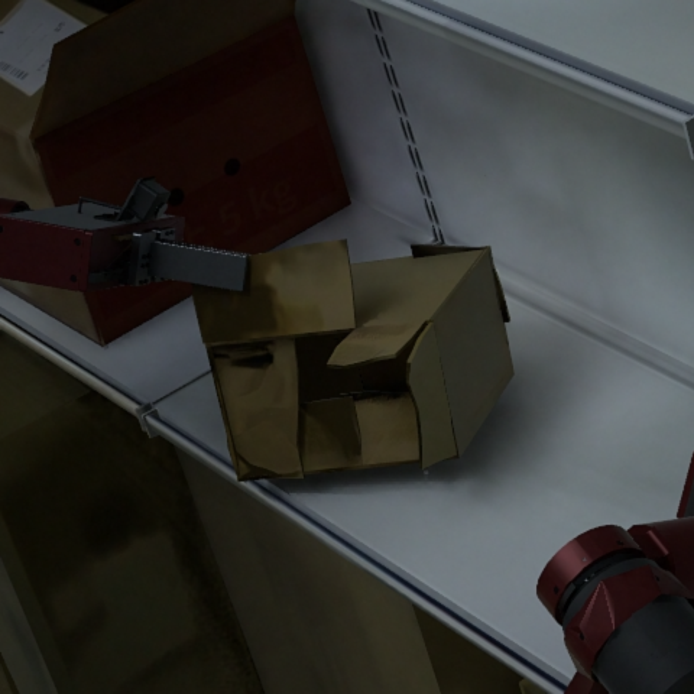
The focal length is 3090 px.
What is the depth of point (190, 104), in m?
2.480
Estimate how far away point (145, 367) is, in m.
2.453
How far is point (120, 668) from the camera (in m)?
2.819
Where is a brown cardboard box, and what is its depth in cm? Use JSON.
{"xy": [273, 350], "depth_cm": 218.1}
